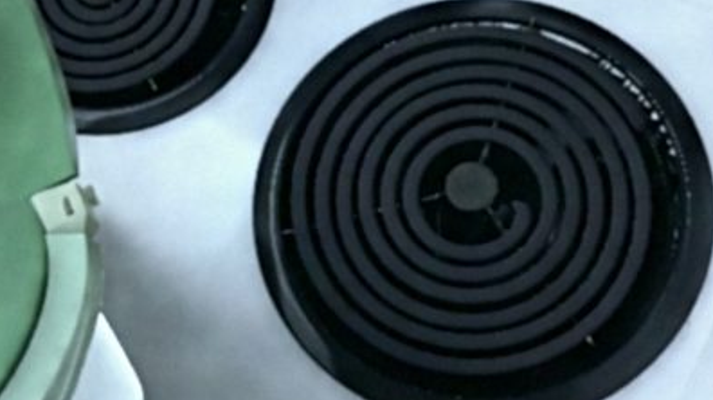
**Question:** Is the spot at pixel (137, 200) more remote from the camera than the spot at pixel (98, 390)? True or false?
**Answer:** true

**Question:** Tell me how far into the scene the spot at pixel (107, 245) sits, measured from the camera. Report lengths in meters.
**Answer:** 0.751 meters

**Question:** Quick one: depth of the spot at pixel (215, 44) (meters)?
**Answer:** 0.798 meters

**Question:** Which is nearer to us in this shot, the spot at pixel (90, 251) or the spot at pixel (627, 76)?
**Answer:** the spot at pixel (90, 251)

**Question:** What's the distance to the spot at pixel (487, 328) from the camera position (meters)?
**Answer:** 0.710 meters

